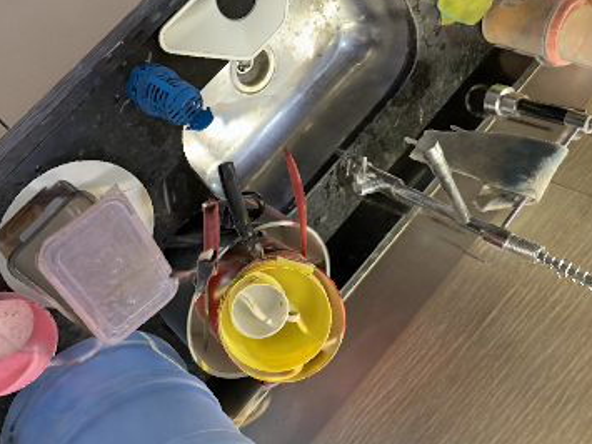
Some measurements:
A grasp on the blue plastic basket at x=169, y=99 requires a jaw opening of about 5 cm.
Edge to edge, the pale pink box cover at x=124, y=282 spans 13 cm.
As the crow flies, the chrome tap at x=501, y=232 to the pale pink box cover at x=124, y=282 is 54 cm.
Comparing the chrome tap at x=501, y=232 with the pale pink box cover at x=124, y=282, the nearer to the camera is the pale pink box cover.
